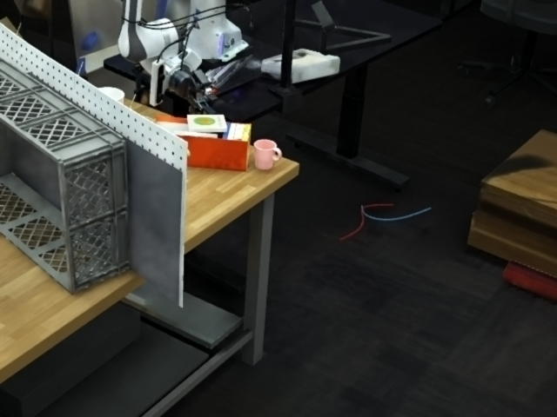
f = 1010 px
farther from camera: the red roll @ [547, 281] or the white board book @ [202, 126]? Return JSON. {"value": "red roll"}
Depth of the pink cup @ [260, 147] from the viewer? Report lengths in feet. Return JSON. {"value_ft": 9.2}
How far off is the point at [546, 149] from the orange box @ [224, 149]? Report lengths in feet. Return JSON. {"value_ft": 5.8}
Depth estimate for the orange box @ [224, 149], please. Report lengths in feet. Return JSON. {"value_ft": 9.0}
Report the depth value at the point at [25, 387]. Report lengths in feet. Return JSON. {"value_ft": 8.8}
What's the depth to the point at [32, 260]? Report lengths in feet. Return JSON. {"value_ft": 7.6}
Of the point at [54, 221] and the point at [546, 149], is the latter farther from the camera? Return JSON. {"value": true}
